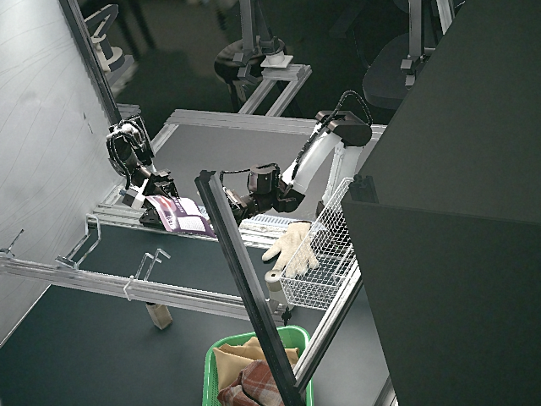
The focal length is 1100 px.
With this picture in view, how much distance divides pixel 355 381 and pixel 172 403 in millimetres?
473

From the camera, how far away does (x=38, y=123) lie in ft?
10.712

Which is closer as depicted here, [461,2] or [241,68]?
[241,68]

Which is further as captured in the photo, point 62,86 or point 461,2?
point 461,2

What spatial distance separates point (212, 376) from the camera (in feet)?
8.853

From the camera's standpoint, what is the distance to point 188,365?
286.6 cm

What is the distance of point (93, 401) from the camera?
112.55 inches

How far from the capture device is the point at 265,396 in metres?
2.612

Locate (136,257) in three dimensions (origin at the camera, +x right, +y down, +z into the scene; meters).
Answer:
(-0.400, 0.163, 3.277)

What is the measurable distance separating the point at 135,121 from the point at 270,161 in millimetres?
613

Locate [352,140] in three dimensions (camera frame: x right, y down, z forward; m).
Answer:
(0.212, -0.160, 2.821)

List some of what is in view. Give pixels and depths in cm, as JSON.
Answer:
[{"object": "white wire basket", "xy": [341, 278], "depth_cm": 237.3}, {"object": "purple snack bag", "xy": [186, 219], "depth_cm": 264.1}, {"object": "beige bottle", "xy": [161, 318], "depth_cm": 297.8}]

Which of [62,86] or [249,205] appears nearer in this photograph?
[249,205]

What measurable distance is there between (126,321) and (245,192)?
580mm

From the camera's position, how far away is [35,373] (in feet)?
9.845

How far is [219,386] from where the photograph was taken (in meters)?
2.684

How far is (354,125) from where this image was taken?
9.186 ft

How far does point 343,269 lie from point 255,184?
398 millimetres
